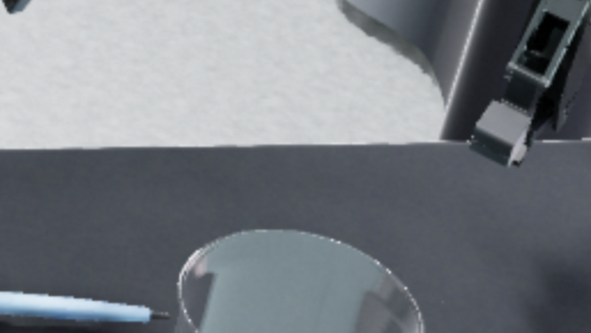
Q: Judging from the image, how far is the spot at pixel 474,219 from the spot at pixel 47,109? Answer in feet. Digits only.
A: 4.4
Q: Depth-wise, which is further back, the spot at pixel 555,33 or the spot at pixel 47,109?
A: spot at pixel 47,109
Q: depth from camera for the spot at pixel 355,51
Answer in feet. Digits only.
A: 9.5
